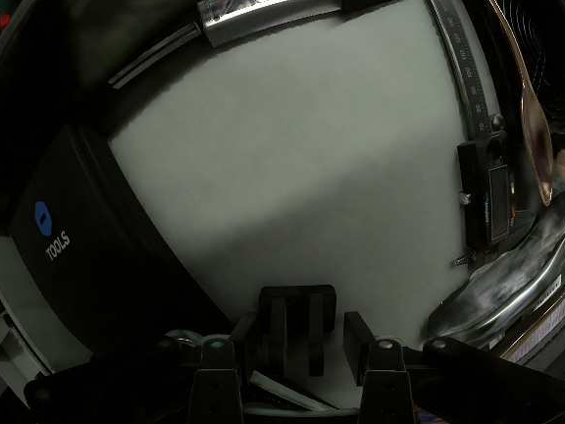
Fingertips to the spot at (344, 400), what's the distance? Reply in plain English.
From the fingertips, the distance to the spot at (344, 400) comes to 0.106 m.
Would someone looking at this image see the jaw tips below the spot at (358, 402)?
No.
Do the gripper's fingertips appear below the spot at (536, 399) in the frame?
No.
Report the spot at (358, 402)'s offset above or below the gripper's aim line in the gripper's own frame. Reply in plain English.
The up/down move of the end effector in its own frame that lines it up with the spot at (358, 402) is 0.098 m down.
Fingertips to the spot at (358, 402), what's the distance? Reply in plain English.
From the fingertips, the distance to the spot at (358, 402) comes to 0.116 m.
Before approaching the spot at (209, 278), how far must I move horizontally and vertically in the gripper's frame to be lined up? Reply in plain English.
To center the spot at (209, 278) on the tool axis, the gripper moves 0.052 m to the left and 0.023 m up.
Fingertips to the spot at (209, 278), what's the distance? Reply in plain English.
From the fingertips, the distance to the spot at (209, 278) comes to 0.057 m.
